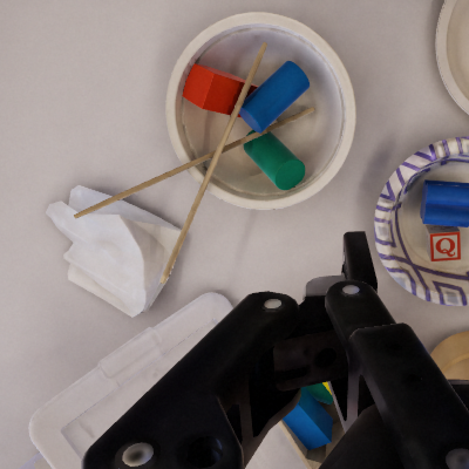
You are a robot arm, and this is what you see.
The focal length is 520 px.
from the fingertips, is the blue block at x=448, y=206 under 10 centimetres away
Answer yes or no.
no

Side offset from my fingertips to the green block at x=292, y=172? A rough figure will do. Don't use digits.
left: five centimetres

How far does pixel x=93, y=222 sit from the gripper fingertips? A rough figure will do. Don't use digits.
thirty-nine centimetres

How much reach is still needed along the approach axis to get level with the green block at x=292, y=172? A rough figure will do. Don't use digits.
twenty-six centimetres

